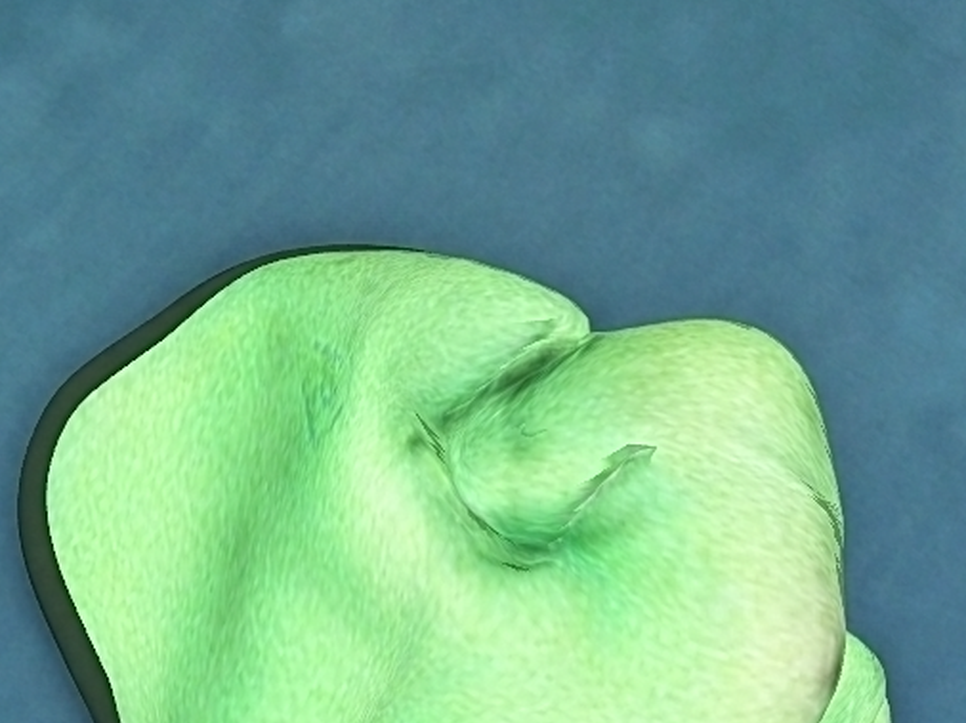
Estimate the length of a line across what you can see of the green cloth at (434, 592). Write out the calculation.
Actual size ≈ 17.5 cm
Edges: (34, 592), (843, 592)
Size in the image = 843 - 34 = 809 px
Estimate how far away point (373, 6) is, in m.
0.422
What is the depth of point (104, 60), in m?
0.408
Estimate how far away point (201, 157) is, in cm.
40.6
